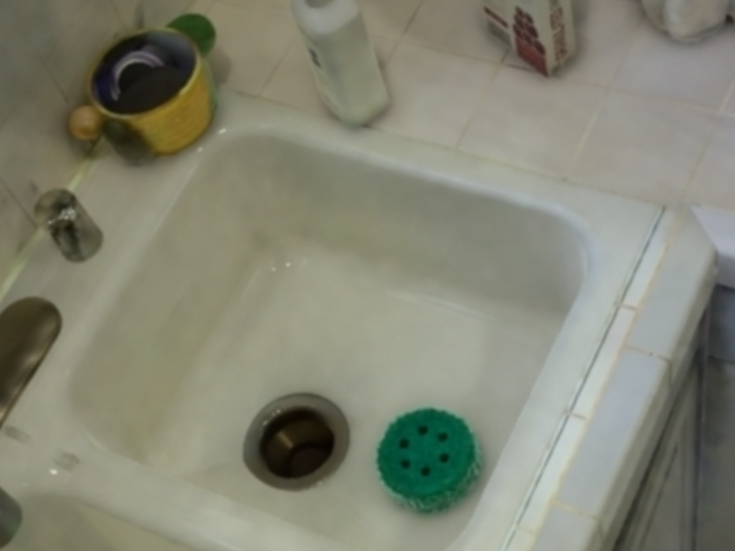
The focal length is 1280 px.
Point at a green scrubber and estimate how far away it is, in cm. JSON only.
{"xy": [448, 464], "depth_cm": 125.8}
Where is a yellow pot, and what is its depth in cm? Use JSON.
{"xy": [124, 135], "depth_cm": 123.4}
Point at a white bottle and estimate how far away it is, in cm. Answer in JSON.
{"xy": [339, 71], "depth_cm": 118.9}
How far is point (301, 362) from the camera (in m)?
1.391
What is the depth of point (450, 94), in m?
1.259
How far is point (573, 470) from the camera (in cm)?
105.9
